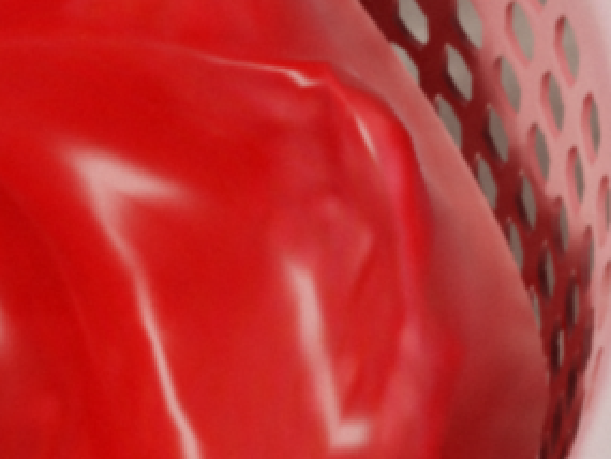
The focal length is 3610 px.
Depth estimate for the point at 367,54, please. Measure in cm. Answer in JSON. -> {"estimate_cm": 60.7}
How much distance separates the camera from the point at 271,183 (cm)? Answer in JSON. -> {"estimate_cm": 58.4}
camera to the point at 7,200 distance pls
Measure in cm. Answer in JSON. -> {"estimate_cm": 61.5}
Need depth of the point at 378,442 from the camera. Measure in cm. Answer in JSON. -> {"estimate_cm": 57.6}
What's the camera depth reading for the point at 346,284 (cm)? Answer in JSON. -> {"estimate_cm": 58.2}
